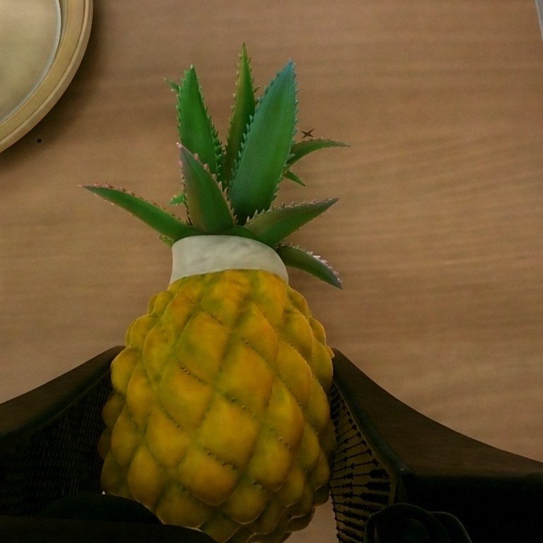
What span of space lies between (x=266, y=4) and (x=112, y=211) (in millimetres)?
127

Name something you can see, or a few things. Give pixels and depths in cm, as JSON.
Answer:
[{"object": "yellow pineapple", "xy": [196, 427], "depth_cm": 7.6}]

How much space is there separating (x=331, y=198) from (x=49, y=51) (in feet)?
0.492

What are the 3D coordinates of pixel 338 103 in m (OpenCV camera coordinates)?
(0.031, -0.078, 0.185)

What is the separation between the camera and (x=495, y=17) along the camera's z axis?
195mm

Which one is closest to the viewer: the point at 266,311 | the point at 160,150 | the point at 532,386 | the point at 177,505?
the point at 177,505

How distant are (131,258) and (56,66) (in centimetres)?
9.5

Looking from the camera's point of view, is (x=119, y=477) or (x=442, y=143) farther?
(x=442, y=143)

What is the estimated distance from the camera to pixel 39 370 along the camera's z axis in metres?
0.160

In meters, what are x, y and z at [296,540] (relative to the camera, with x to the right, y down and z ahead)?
(0.009, 0.099, 0.146)

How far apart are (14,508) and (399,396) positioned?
132 mm

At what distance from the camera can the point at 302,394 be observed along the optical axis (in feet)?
0.277

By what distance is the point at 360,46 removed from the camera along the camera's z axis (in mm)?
192

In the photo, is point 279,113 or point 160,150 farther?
point 160,150

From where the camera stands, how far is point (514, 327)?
0.163 metres

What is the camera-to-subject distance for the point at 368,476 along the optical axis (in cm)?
6.5

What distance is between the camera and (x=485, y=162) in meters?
0.178

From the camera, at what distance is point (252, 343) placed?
86 millimetres
